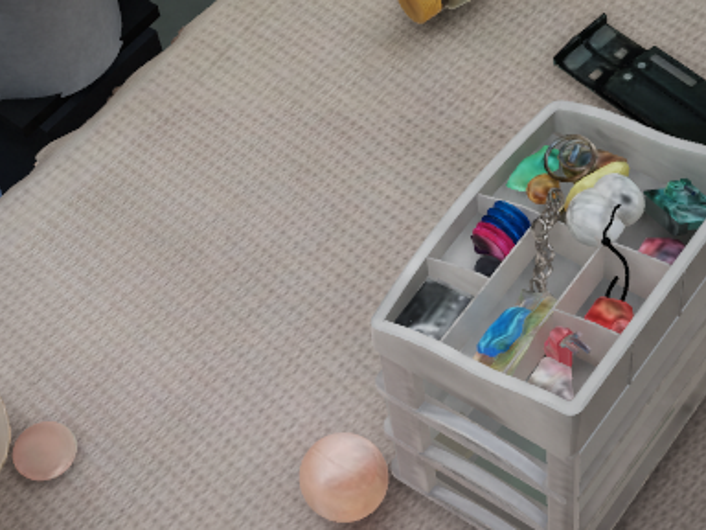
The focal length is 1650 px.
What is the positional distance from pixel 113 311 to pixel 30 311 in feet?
0.223

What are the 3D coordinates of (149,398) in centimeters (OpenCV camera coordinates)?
(-15.5, 10.2, 124.9)

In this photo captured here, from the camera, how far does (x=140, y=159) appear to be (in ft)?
4.533

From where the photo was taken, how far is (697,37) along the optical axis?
1.393m

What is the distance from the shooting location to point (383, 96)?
1392mm

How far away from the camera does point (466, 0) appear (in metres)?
1.417

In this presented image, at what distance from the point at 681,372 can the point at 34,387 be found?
0.489 metres

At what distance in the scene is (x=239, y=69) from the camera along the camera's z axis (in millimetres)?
1427

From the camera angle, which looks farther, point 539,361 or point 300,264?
point 300,264

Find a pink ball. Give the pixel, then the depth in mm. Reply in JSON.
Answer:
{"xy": [339, 460], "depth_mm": 1137}

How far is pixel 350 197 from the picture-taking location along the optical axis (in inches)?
52.62

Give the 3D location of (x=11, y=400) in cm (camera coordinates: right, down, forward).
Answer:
(-26.3, 10.4, 126.1)

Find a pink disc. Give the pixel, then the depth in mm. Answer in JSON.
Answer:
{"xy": [45, 460], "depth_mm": 1221}

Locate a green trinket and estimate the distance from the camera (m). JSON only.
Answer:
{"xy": [526, 173], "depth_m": 1.085}

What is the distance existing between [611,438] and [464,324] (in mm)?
125

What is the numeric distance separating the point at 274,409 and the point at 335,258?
0.141m

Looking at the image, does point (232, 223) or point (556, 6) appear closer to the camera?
point (232, 223)

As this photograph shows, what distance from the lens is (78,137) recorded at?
1.403 meters

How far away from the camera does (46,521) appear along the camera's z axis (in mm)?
1199

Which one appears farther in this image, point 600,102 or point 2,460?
point 600,102
